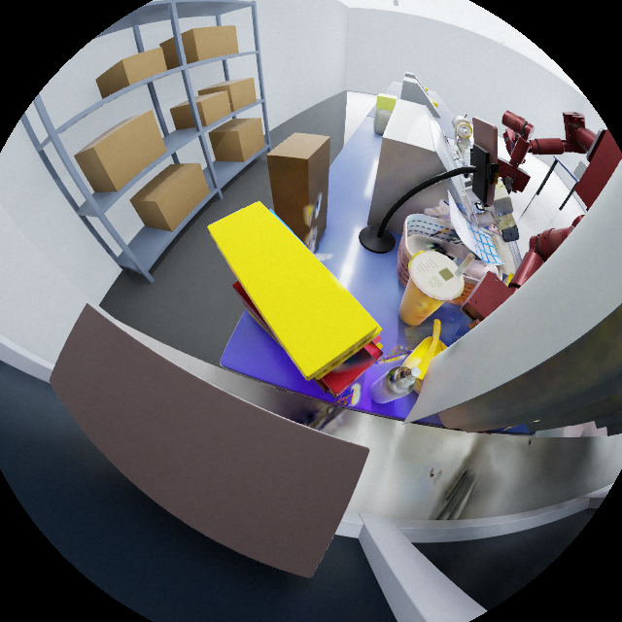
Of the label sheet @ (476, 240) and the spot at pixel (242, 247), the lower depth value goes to the spot at pixel (242, 247).
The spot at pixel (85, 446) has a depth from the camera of 17 centimeters.
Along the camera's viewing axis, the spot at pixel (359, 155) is 78 centimeters out.
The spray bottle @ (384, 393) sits 31 centimeters from the camera.
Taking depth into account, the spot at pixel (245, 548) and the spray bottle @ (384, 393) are 26 centimeters apart.
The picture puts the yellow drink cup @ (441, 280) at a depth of 33 centimeters.
